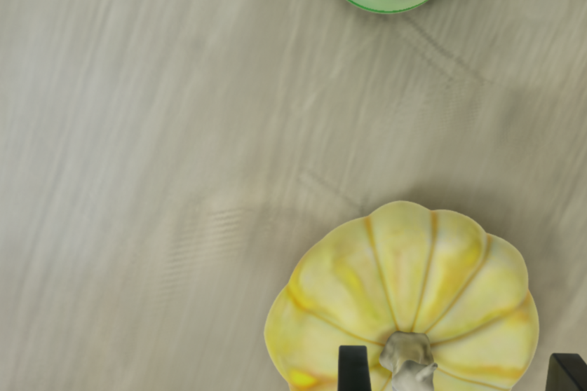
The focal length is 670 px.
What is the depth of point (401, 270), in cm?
29.4
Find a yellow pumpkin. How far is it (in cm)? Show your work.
Pixel: (419, 271)
Endpoints: (300, 259), (510, 390)
Size in pixels = √((510 - 300)² + (390 - 259)²) = 248 px
Physical size ≈ 11.6 cm
Distance from the camera = focal length × physical size / size in pixels = 670 × 11.6 / 248 = 31.3 cm
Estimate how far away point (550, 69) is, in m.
0.332
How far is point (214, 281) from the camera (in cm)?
36.3
